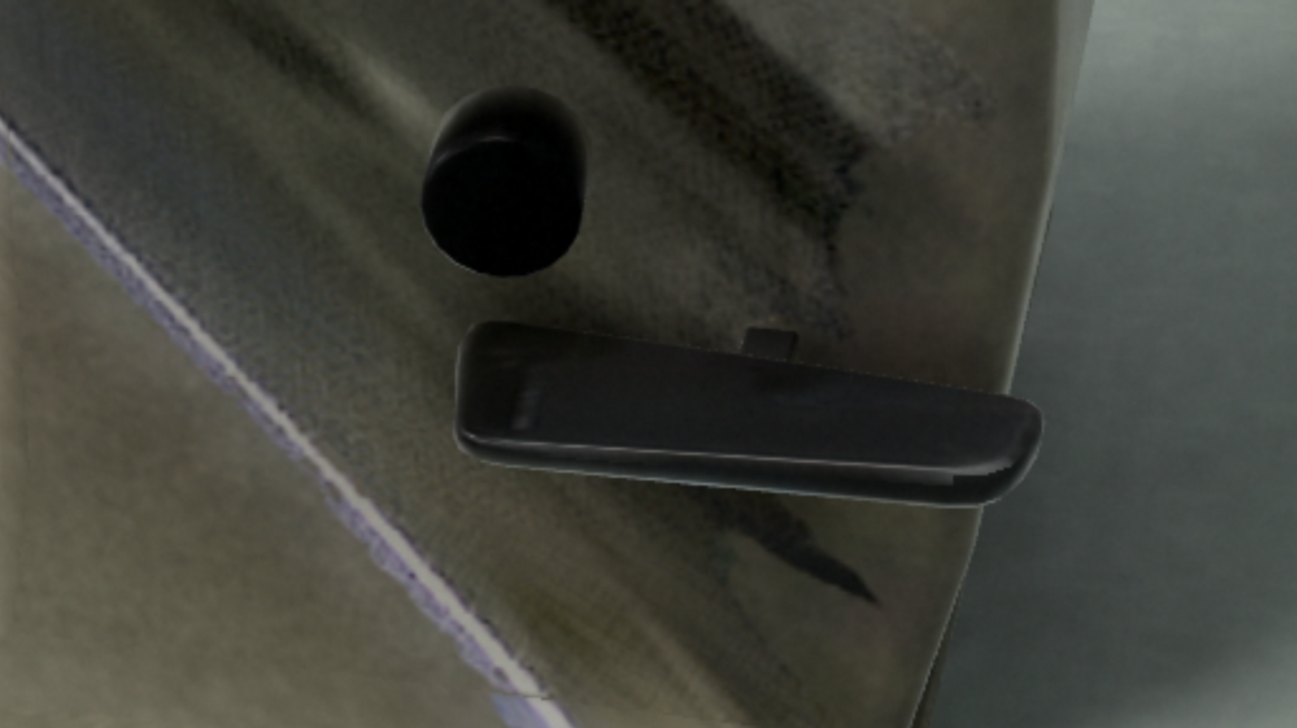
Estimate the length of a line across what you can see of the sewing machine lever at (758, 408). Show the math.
Real span ≈ 6.5 cm
Endpoints: (455, 380), (1041, 435)
Span in pixels = √((1041 − 455)² + (435 − 380)²) = 589 px
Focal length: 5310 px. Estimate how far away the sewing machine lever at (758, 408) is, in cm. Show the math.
Distance from the camera = focal length × real span / span in pixels = 5310 × 6.5 / 589 = 58.6 cm
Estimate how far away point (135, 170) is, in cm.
60.7
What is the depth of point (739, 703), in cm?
62.0
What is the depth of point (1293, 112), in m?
0.77
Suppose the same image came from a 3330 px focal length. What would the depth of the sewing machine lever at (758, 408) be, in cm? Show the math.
Distance from the camera = focal length × real span / span in pixels = 3330 × 6.5 / 589 = 36.7 cm
